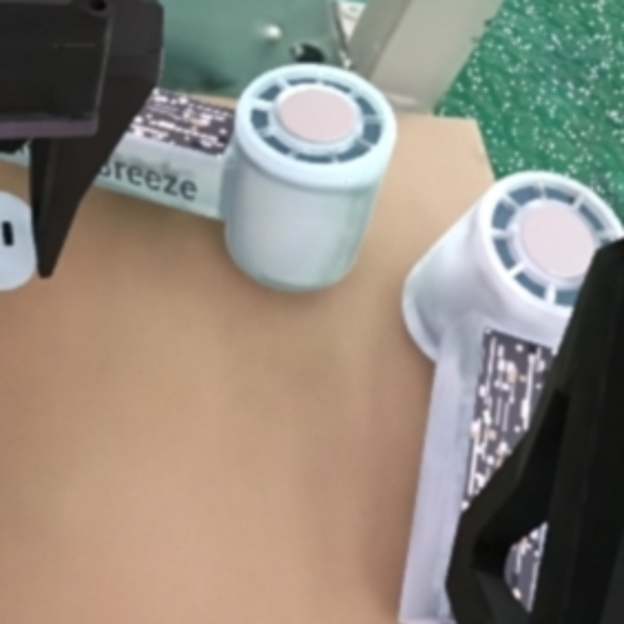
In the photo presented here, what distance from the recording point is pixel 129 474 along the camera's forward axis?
0.264 m

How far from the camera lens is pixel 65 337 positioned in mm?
280

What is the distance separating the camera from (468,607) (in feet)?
0.447

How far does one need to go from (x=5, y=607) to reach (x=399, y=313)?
17.3cm

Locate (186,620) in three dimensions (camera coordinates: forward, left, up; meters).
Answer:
(0.248, 0.037, -0.088)

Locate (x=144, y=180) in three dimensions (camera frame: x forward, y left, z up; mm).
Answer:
(294, 59, 46)

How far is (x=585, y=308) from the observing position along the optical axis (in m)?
0.096

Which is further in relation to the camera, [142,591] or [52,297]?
[52,297]

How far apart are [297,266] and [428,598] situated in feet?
0.371

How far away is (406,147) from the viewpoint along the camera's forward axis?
380mm

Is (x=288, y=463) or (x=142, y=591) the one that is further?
(x=288, y=463)

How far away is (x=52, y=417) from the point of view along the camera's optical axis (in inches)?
10.41

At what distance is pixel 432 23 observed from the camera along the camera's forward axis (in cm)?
35.2

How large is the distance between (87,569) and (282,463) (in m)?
0.071

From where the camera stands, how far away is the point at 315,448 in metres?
0.290

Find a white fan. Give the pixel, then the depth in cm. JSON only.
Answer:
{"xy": [279, 211], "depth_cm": 27.6}

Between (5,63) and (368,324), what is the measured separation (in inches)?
9.32
